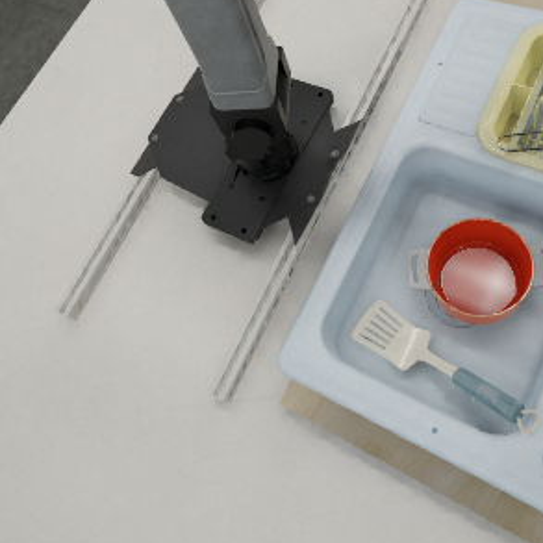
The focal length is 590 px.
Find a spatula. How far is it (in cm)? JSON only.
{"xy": [508, 406], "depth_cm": 43.1}
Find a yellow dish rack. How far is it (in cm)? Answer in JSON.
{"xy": [529, 80], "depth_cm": 58.3}
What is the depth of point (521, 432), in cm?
42.7
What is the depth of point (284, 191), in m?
0.64
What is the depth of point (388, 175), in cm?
53.2
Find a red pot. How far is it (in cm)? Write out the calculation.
Position in the image: (473, 291)
Edges: (452, 224), (511, 314)
Apparent size = sqrt((511 - 452)^2 + (314 - 224)^2) = 108 px
Physical size: about 9.0 cm
Distance = focal length * physical size / apparent size = 590 * 9.0 / 108 = 49.2 cm
